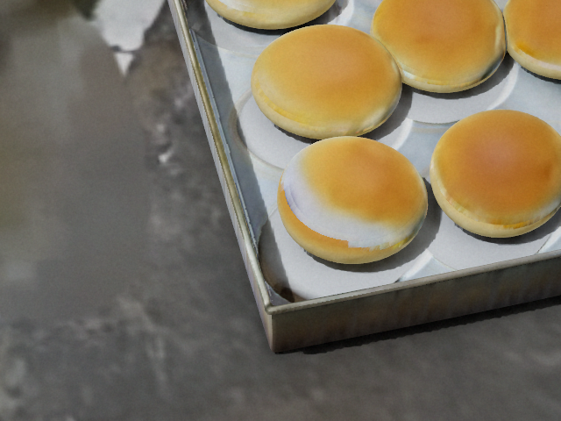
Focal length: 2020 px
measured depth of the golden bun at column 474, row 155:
5 ft
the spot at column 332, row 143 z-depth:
5 ft
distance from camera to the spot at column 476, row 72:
5 ft
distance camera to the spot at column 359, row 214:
5 ft
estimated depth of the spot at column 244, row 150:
5 ft
